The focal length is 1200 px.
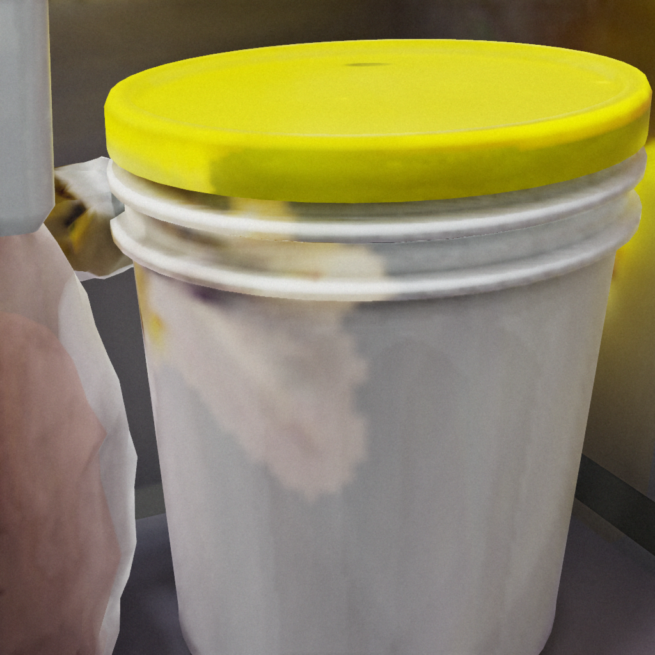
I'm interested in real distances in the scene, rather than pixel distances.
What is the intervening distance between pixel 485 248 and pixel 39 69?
0.22m

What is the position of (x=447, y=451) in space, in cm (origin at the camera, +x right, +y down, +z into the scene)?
(3.6, 3.8, 36.5)

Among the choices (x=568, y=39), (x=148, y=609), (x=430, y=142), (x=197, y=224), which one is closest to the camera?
(x=430, y=142)

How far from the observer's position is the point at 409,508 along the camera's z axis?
0.37m

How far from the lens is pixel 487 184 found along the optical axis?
326 mm

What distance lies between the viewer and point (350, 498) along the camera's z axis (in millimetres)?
369

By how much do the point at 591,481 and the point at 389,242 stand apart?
25.5 cm

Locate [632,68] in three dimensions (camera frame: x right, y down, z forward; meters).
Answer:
(0.104, -0.088, 0.408)

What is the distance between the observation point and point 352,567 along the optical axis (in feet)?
1.25

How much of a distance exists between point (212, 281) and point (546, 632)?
0.20m

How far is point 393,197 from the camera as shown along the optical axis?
323 mm

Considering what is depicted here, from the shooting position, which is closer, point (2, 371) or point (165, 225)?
point (2, 371)

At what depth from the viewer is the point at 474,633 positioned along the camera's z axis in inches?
15.83

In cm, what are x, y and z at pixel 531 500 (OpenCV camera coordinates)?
(6.7, 5.7, 39.3)

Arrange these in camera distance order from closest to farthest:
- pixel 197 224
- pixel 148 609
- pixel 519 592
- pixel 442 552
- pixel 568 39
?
pixel 197 224, pixel 442 552, pixel 519 592, pixel 148 609, pixel 568 39

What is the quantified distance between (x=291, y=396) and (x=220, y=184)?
6.8 cm

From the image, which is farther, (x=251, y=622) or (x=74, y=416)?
(x=251, y=622)

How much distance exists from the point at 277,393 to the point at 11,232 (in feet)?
0.73

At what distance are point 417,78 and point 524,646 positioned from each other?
20.3 centimetres

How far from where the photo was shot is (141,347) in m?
0.52

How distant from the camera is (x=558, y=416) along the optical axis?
387mm

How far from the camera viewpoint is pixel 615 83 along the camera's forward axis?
403 mm

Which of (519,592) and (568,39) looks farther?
(568,39)
